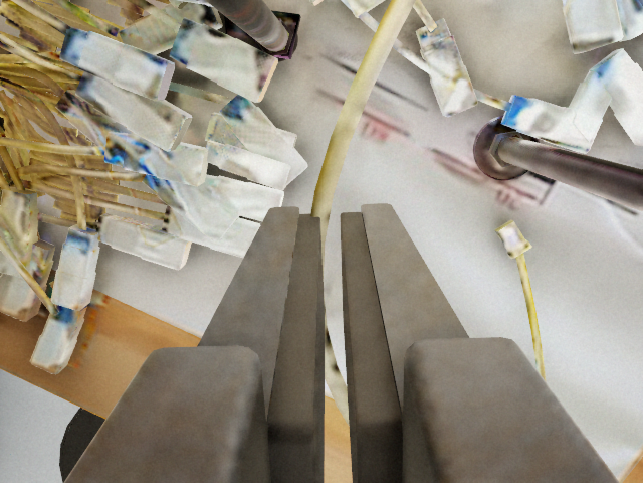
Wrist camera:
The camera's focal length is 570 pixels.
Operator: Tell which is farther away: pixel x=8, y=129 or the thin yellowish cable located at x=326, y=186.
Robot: Pixel x=8, y=129.
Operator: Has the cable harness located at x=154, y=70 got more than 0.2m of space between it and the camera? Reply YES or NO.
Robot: NO.
